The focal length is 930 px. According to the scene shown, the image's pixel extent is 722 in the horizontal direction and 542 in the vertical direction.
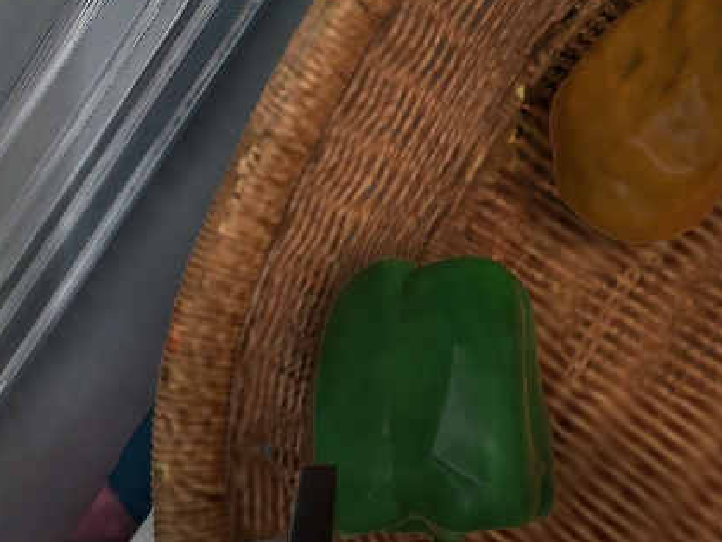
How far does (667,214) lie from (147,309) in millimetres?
538

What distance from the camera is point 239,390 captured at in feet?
0.919

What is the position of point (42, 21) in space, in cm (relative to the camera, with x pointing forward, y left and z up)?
(46.6, 15.8, 12.4)

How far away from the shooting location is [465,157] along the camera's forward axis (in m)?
0.307

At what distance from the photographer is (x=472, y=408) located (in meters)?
0.239

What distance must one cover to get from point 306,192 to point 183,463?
0.085 m

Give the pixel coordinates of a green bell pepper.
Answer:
[446, 332]

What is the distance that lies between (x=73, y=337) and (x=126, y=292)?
49mm

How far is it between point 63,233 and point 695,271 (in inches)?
12.40

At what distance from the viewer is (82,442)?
2.535 ft

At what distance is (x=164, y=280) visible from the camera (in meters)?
0.721

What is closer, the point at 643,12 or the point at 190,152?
the point at 643,12

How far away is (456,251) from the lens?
310mm

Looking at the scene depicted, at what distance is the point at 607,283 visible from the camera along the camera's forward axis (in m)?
0.292

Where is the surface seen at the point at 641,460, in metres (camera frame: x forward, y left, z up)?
(0.285, -0.087, -0.059)

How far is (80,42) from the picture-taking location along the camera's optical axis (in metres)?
0.454

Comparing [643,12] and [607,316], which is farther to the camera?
[607,316]

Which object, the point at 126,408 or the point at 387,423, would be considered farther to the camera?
the point at 126,408
